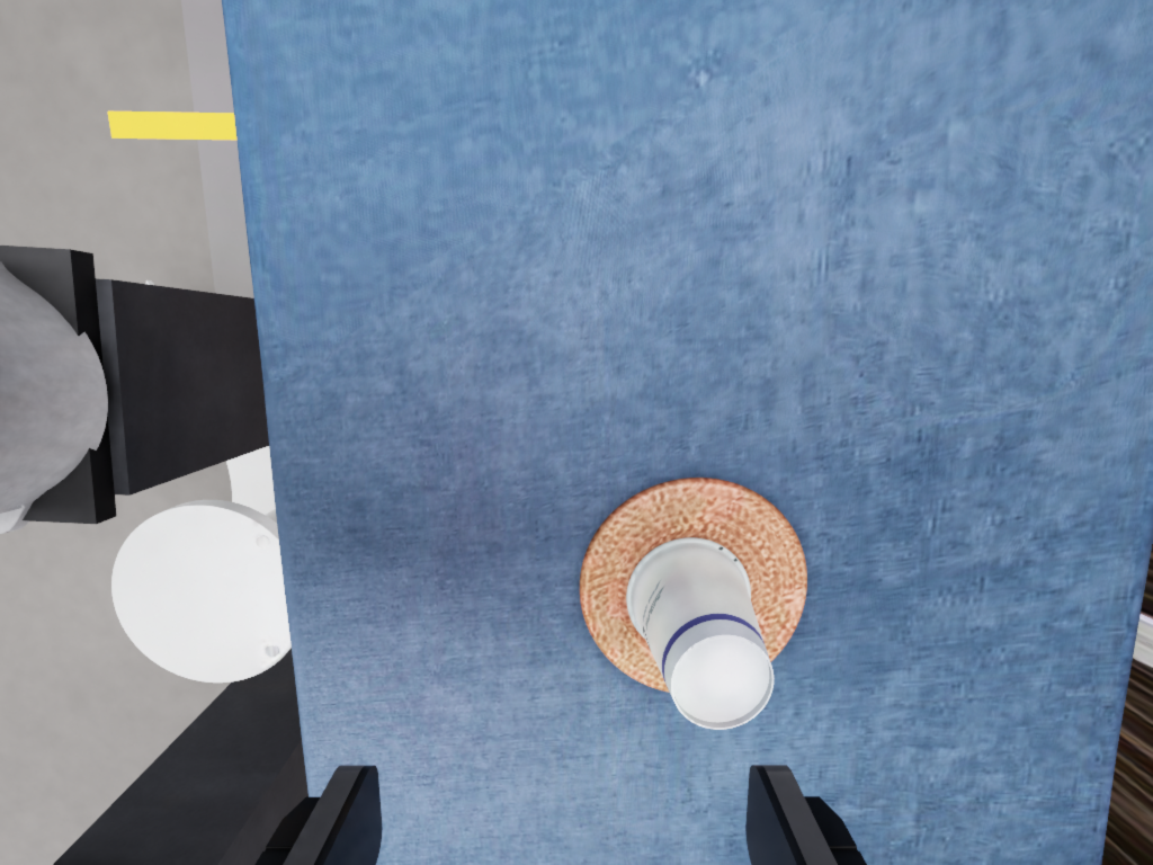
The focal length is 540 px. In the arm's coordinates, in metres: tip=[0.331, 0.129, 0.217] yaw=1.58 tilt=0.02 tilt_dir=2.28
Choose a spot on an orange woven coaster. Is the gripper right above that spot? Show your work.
Orange woven coaster: pixel (765, 560)
Spot straight below the gripper: (566, 482)
Offset right in the picture ≈ 0.136 m
Offset up in the picture ≈ -0.053 m
Picture right, in the arm's axes = (cos(yaw), sin(yaw)) = (cos(1.58), sin(1.58)) = (-0.009, 1.000)
Picture up, in the arm's axes = (-sin(yaw), cos(yaw)) = (-1.000, -0.009)
Move = offset right · picture right + offset up · picture up = 0.136 · (-0.009, 1.000) + (-0.053) · (-1.000, -0.009) = (0.052, 0.136) m
Target = tip + move = (0.331, 0.129) + (0.052, 0.136) = (0.383, 0.265) m
Length of the move = √(0.052² + 0.136²) = 0.146 m
Lined up (within 0.02 m)? 0.146 ≥ 0.02, so no
